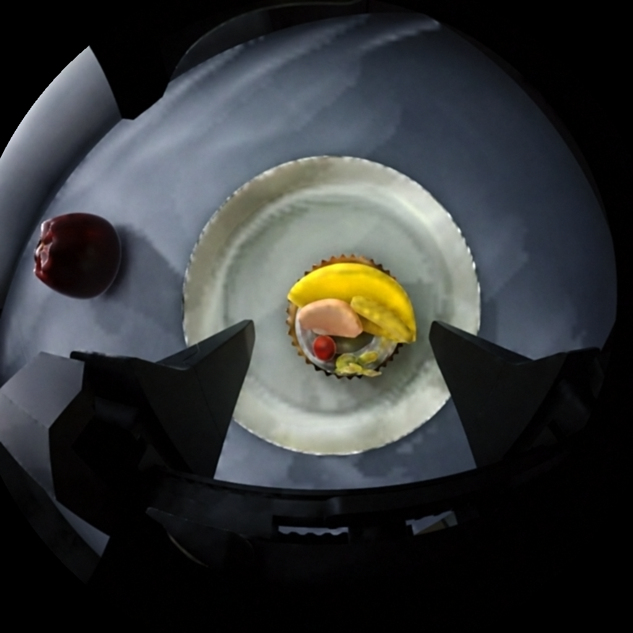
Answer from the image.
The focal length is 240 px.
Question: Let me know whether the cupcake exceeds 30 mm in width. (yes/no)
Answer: yes

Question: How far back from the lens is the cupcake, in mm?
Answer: around 97 mm

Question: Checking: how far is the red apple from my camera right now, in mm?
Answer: around 115 mm

